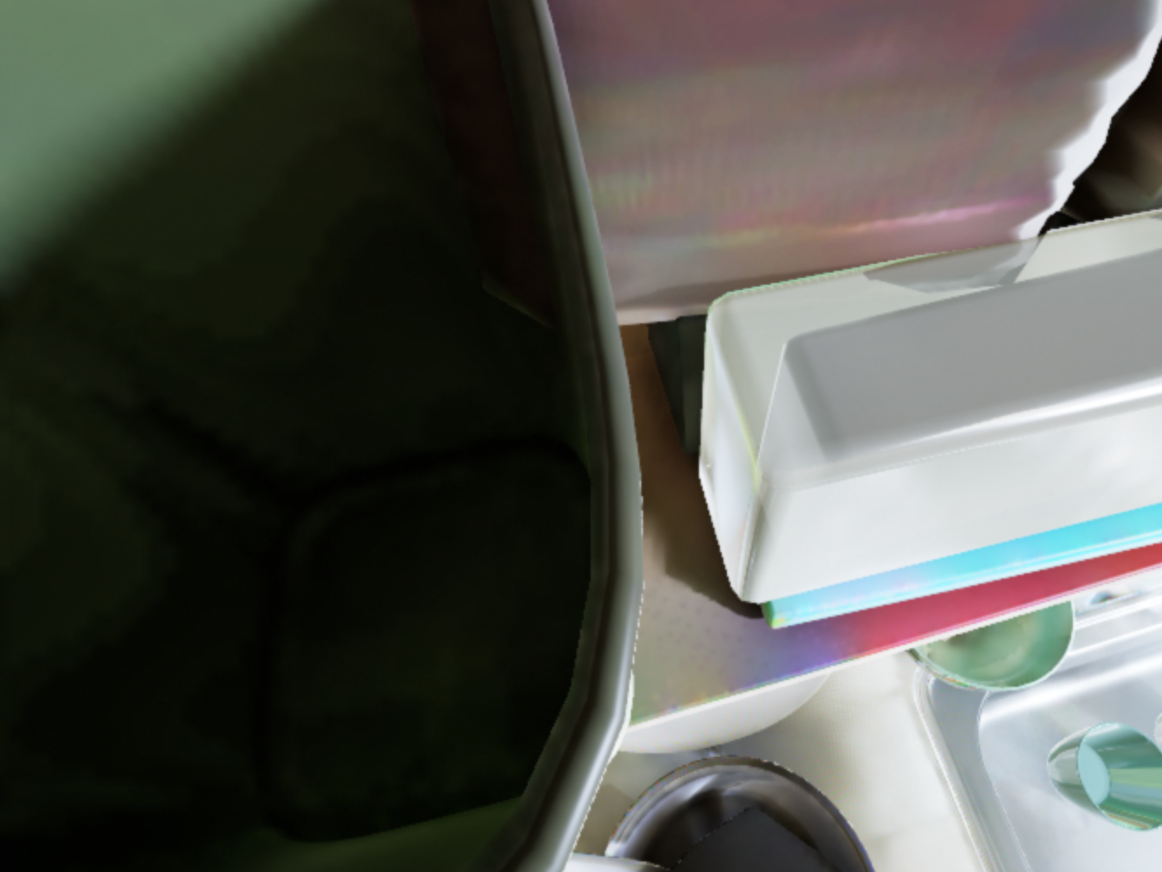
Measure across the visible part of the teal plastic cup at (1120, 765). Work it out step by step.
Physical size ≈ 8.8 cm
Opposite edges: (1095, 816), (1138, 730)
Apparent size = √((1138 - 1095)² + (816 - 730)²) = 96 px
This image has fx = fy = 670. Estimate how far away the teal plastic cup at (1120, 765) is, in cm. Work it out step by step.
Depth = focal length · physical size / apparent size = 670 · 8.8 / 96 = 61.4 cm
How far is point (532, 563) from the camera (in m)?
0.176
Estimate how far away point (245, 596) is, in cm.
16.3
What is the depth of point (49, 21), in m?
0.087
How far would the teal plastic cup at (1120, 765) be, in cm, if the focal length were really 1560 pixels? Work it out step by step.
Depth = focal length · physical size / apparent size = 1560 · 8.8 / 96 = 143.0 cm
